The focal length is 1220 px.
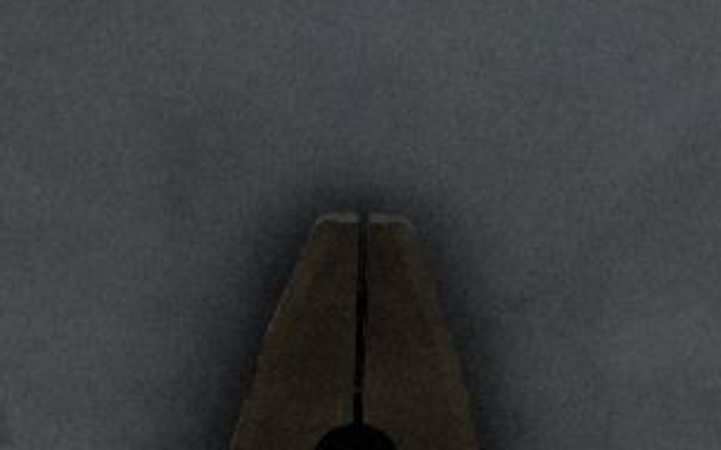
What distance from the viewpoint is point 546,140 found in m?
0.11

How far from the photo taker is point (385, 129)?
107mm

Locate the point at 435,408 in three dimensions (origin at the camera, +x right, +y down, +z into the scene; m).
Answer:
(0.006, 0.014, 0.097)

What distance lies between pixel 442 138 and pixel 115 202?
0.097 ft

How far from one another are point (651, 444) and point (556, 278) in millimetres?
17

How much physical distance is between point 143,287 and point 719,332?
51 mm

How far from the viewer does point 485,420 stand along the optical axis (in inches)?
4.38

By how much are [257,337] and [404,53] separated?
0.03m

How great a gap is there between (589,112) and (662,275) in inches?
0.63

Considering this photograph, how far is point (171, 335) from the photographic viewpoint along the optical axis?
0.11m

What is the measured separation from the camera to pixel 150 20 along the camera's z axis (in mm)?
105

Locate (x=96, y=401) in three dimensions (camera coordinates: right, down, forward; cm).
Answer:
(-2.4, 1.6, 11.1)

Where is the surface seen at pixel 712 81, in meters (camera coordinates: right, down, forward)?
(0.030, -0.012, 0.107)

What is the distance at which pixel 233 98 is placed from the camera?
0.350ft

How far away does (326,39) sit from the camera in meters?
0.11

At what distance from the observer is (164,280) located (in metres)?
0.11

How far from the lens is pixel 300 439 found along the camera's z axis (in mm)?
97
